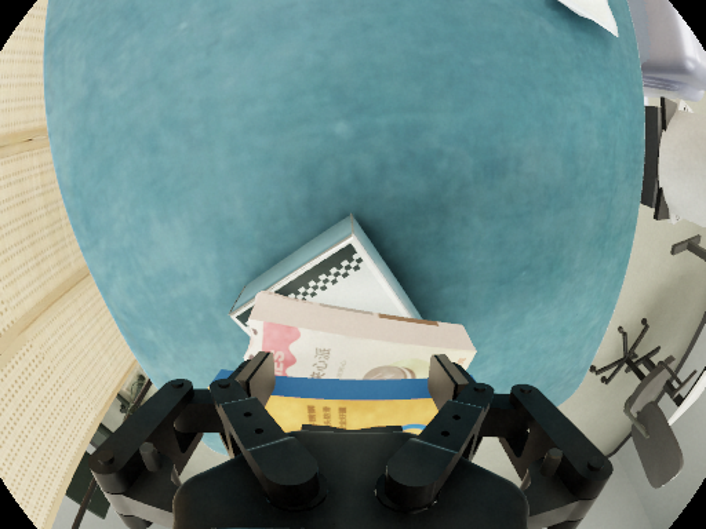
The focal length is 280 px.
the white box @ (348, 272) camera distance = 20 cm.
camera proximity point (388, 263) vs point (217, 419) = Point (217, 419).
which nearer point (520, 328) or point (509, 192) = Point (509, 192).
point (248, 69) depth estimate = 17 cm.
point (509, 32) range from camera = 16 cm.
point (439, 132) camera distance = 20 cm.
